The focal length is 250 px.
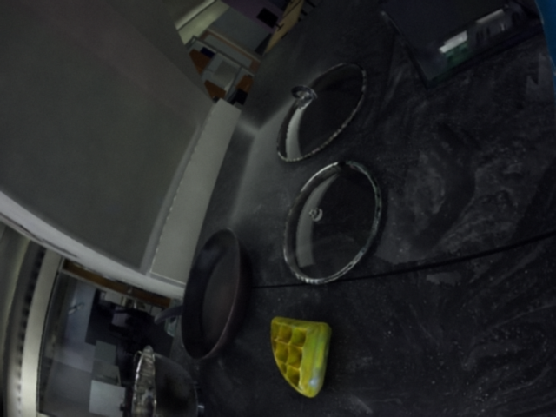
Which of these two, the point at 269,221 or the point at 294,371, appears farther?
the point at 269,221

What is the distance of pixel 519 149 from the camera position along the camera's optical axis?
0.14 metres

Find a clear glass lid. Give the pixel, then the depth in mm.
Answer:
(348,220), 258 mm

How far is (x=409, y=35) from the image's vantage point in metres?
0.28

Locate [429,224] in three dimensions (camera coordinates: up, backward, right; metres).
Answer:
(-0.015, -0.199, 0.141)

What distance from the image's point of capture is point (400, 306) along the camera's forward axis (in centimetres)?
19.1

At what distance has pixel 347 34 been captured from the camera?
1.662ft

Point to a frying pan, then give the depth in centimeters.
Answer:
[209, 334], 44.7 centimeters

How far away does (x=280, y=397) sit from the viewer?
244 millimetres

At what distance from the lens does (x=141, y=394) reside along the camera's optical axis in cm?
40.5

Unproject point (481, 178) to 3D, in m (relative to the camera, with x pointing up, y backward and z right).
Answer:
(0.027, -0.167, 0.183)

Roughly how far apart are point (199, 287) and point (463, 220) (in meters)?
0.55

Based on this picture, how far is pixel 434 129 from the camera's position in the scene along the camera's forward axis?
0.23 meters

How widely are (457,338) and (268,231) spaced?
1.116 ft

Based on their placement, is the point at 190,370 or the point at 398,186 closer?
the point at 398,186

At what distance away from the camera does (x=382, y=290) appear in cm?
21.3

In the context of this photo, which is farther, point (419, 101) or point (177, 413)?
point (177, 413)

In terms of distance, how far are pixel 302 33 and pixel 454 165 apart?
38.20 inches

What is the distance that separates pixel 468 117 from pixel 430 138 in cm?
5.2
